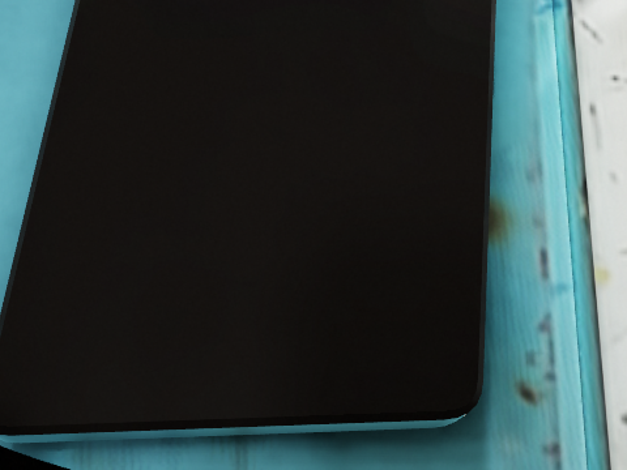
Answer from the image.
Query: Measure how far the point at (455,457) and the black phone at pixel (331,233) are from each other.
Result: 4.2 cm
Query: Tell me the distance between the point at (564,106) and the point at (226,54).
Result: 6.4 cm
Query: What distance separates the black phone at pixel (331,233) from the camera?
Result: 14.8 cm
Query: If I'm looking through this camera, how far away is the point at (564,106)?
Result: 16.9 cm
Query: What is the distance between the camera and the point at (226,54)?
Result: 16.0 cm
